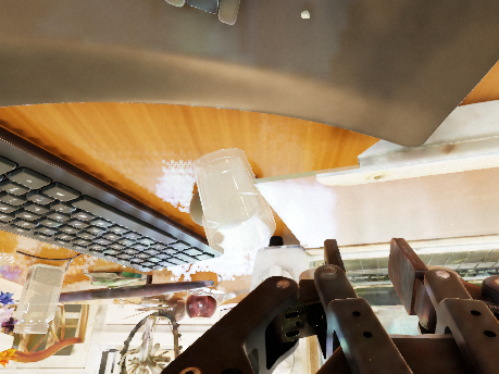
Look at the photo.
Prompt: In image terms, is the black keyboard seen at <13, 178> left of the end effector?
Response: yes

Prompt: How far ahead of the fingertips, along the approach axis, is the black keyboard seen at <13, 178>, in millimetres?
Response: ~68 mm

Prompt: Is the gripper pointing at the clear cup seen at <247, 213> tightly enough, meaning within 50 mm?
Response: no

